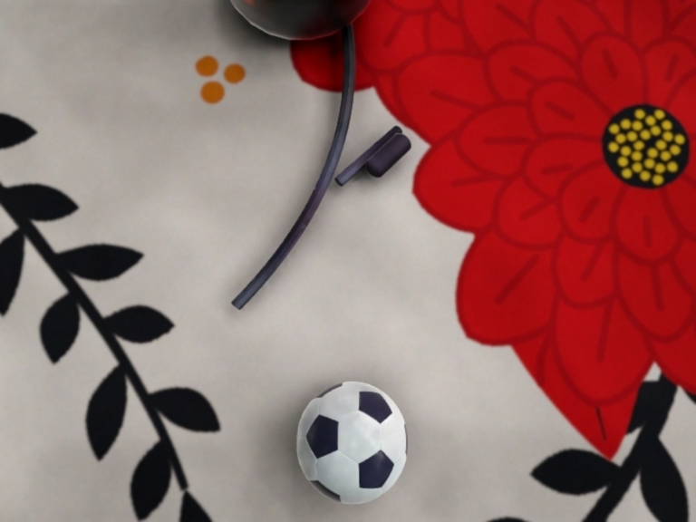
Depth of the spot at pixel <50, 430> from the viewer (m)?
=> 0.142 meters
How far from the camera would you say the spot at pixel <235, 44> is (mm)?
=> 157 millimeters
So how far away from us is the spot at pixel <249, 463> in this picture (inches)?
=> 5.6 inches
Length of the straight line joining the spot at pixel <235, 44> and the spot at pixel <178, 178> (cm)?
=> 5.8 centimeters
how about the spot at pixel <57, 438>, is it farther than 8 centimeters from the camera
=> Yes
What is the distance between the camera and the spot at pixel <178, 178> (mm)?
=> 151 millimeters
